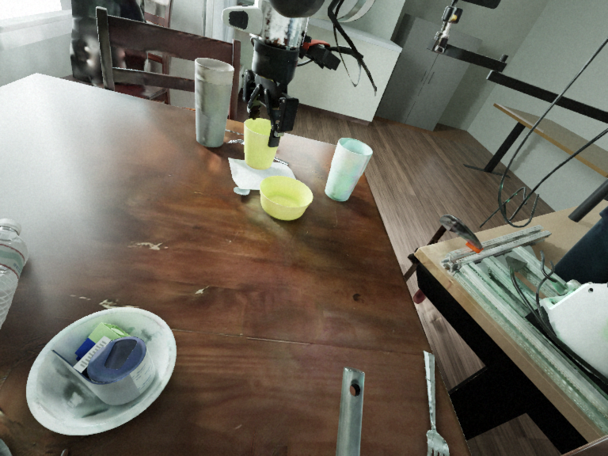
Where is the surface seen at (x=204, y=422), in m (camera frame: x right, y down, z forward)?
(-0.113, 0.221, 0.337)

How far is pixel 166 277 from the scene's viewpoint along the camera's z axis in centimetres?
46.6

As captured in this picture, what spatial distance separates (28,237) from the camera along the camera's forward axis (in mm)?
455

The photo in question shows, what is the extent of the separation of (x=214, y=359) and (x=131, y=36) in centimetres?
99.6

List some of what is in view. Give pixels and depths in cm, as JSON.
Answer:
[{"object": "tall grey cup", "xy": [214, 132], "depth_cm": 77.7}, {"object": "chair", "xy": [116, 27], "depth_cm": 87.5}, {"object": "pale teal cup", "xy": [352, 165], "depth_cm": 69.1}, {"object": "yellow cup", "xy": [252, 142], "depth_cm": 57.2}, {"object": "yellow bowl", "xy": [283, 203], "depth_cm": 69.0}]

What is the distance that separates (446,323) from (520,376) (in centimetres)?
113.8

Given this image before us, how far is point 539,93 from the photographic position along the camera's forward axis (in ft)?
2.85

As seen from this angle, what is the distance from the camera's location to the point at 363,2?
0.39 meters

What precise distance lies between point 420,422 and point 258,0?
638 millimetres

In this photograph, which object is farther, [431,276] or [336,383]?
[431,276]

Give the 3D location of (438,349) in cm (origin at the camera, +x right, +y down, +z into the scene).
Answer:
(65.5, 58.9, 143.9)

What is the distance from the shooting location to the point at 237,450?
32.5 cm

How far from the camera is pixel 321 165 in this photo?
35.50 inches

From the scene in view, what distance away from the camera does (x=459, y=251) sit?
640 millimetres

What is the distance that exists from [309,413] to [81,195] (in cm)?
54.0

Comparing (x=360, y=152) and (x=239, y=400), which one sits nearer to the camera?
(x=239, y=400)

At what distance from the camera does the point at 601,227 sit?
624 millimetres

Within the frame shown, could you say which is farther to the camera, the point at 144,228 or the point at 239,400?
the point at 144,228
